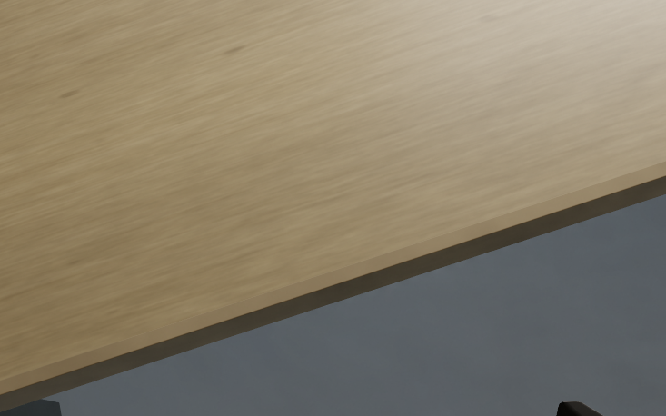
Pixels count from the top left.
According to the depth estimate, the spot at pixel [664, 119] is 28 cm from the camera.
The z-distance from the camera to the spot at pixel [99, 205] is 29 cm.
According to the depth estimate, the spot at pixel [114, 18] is 32 cm from the camera.
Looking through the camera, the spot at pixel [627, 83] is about 28 cm away.
